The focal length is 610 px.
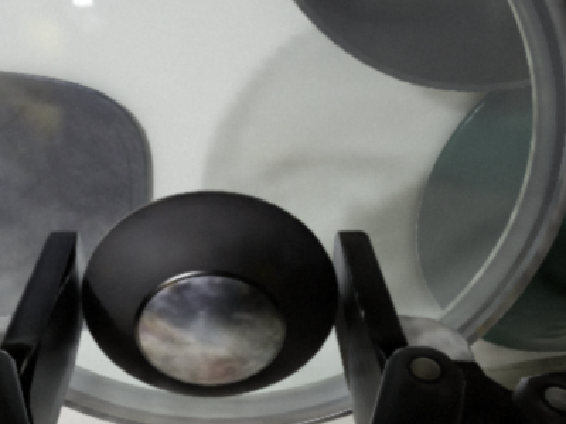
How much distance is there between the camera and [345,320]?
0.128m

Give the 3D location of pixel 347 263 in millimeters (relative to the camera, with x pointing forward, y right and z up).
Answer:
(127, 13, -10)

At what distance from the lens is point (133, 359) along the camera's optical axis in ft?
0.417

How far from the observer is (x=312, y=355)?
137 mm

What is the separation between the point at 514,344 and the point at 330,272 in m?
0.377

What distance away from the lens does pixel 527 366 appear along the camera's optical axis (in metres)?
0.481

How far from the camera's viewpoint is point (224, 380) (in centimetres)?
13.0

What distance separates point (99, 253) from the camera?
11.9cm

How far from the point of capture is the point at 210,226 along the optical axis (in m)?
0.115

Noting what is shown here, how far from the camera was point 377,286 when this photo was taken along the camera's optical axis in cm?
12.0

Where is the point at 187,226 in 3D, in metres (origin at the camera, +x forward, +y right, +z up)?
(0.114, -0.018, -0.003)

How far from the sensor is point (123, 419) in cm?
20.6

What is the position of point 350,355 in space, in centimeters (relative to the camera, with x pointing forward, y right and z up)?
(12.1, 1.3, -2.8)

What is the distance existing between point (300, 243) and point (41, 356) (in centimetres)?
5.2
